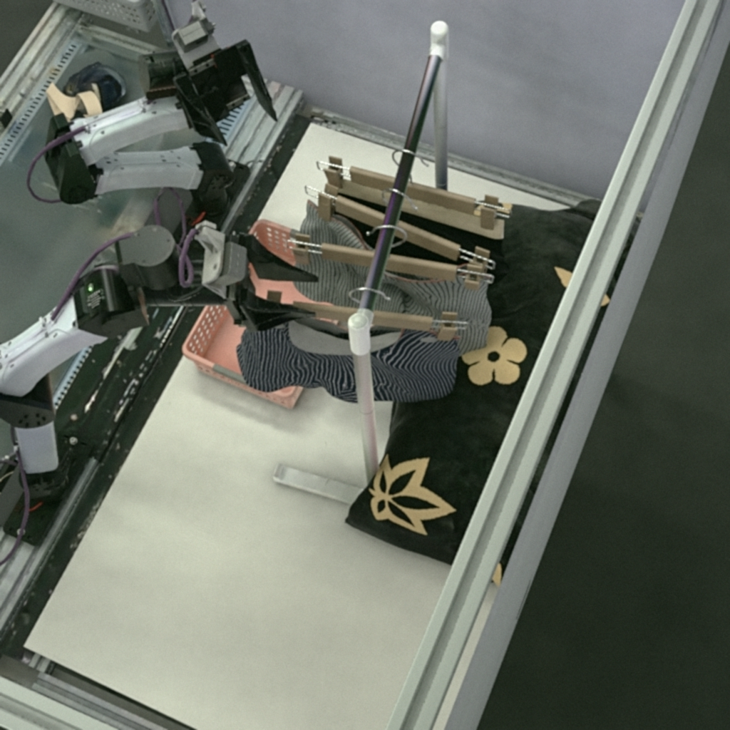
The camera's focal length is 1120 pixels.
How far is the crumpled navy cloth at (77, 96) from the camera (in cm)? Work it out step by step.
Real size ~ 15.3 cm
Opposite edges: (52, 109), (122, 75)
Size in pixels = sqrt((122 - 52)**2 + (109 - 75)**2) = 78 px
Depth = focal length * real size / size in pixels = 1120 * 15.3 / 78 = 219.7 cm
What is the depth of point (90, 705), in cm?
179.3
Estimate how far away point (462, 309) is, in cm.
163.4
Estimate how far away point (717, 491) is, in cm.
261.9
